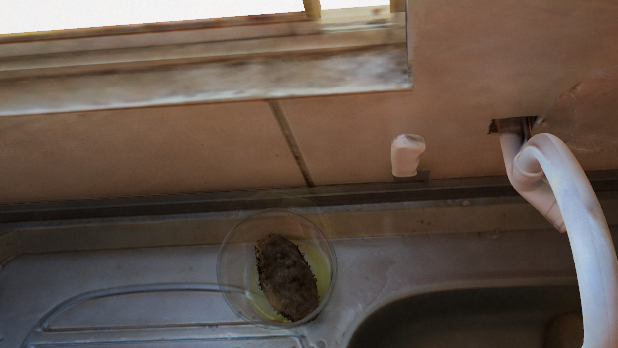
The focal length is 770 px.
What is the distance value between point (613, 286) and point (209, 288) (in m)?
0.512

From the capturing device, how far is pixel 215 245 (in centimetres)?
84.4

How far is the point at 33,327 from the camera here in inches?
33.14

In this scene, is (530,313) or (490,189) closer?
(490,189)

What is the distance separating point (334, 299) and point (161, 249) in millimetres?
201

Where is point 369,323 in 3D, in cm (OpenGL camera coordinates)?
(6.4, -15.9, -81.5)

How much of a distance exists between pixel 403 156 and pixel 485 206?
206 mm

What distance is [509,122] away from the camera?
2.101 feet

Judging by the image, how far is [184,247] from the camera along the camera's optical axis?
84.8 cm

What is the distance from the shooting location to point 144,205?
0.831 metres

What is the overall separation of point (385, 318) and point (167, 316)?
23.5 centimetres

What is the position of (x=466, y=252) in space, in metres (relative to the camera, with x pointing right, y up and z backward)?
(0.166, -0.082, -0.807)

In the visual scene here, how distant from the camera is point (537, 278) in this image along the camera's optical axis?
0.790 metres

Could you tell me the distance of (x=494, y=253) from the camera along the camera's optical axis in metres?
0.803

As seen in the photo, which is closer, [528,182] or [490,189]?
[528,182]

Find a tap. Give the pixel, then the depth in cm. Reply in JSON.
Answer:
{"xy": [596, 258], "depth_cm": 40.3}

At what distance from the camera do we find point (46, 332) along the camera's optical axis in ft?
2.750

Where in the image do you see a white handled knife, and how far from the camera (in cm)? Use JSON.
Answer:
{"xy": [401, 163], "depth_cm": 66.9}

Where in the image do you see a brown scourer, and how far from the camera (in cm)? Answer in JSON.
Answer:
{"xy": [291, 293], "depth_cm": 79.0}

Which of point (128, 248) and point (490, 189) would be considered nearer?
point (490, 189)
